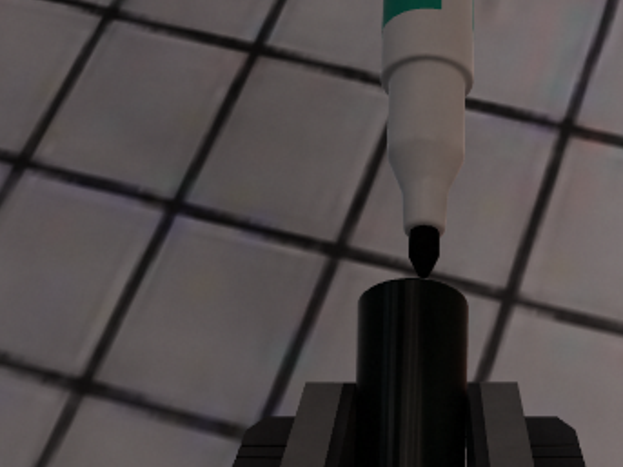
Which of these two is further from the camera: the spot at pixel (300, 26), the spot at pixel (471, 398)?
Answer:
The spot at pixel (300, 26)
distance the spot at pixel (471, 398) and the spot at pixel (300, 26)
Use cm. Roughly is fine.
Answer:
Approx. 19 cm
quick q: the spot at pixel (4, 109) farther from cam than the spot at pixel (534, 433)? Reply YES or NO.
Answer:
YES
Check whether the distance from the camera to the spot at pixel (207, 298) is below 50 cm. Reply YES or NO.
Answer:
YES
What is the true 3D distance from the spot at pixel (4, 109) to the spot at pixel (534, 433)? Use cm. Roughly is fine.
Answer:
Approx. 20 cm
